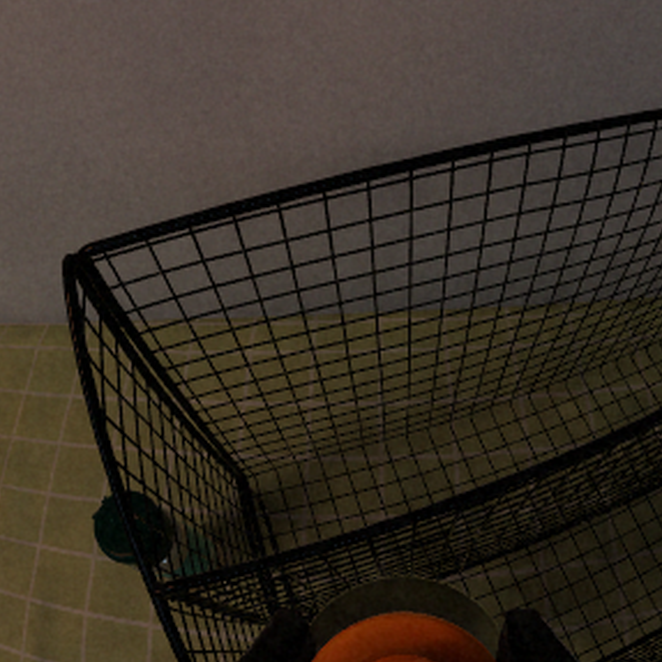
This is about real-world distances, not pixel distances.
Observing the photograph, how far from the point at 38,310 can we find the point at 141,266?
131 millimetres

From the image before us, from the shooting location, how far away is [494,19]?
0.698 feet

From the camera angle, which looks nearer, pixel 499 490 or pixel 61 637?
pixel 499 490

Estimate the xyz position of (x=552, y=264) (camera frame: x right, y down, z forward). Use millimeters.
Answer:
(152, -44, 359)

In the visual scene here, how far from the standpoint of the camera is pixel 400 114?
26.2 centimetres

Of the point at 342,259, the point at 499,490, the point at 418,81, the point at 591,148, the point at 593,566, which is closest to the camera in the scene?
the point at 499,490

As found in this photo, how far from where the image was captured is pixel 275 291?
1.292ft

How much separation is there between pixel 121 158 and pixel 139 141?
1.8cm

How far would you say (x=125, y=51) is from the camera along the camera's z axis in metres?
0.233

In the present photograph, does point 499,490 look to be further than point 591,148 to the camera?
No

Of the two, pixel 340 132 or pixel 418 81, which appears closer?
pixel 418 81

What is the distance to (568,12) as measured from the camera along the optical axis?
205mm

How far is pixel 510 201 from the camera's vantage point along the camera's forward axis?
31.1 centimetres

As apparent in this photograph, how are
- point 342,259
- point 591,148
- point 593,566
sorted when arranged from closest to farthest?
point 591,148 < point 593,566 < point 342,259

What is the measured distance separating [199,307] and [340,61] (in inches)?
9.09

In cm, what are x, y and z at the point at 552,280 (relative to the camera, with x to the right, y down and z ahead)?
(15.8, -3.5, 37.5)

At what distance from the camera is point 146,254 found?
1.191ft

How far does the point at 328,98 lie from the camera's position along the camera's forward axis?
25.6cm

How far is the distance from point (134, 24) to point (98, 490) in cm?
29.3

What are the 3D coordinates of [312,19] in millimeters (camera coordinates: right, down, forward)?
(-11, -136, 219)

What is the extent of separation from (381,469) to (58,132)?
0.279 m

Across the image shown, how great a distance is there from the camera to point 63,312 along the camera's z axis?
429 millimetres

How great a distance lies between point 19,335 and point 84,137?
9.27 inches
